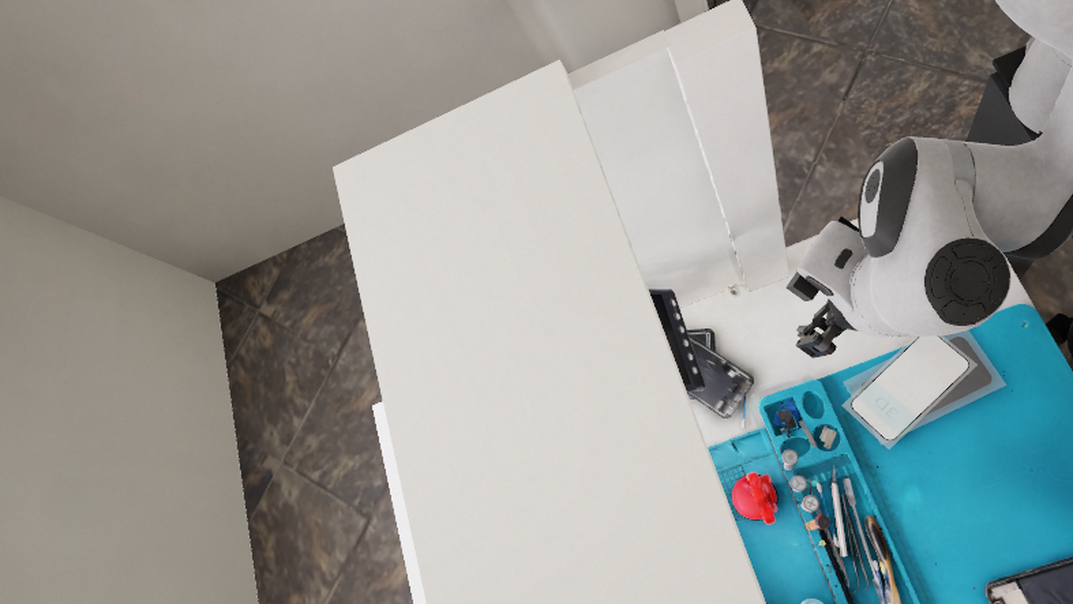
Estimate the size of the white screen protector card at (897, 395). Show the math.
Physical span ≈ 15.5 cm
Opposite edges: (865, 427), (952, 343)
Span in pixels = √((952 − 865)² + (427 − 343)²) = 121 px
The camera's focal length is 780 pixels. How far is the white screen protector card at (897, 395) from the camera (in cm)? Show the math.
Distance = focal length × physical span ÷ span in pixels = 780 × 15.5 ÷ 121 = 99.9 cm
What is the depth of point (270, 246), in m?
2.341
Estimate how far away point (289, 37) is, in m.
1.630
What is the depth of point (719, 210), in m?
0.851
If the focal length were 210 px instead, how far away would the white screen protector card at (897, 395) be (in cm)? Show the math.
Distance = focal length × physical span ÷ span in pixels = 210 × 15.5 ÷ 121 = 26.9 cm
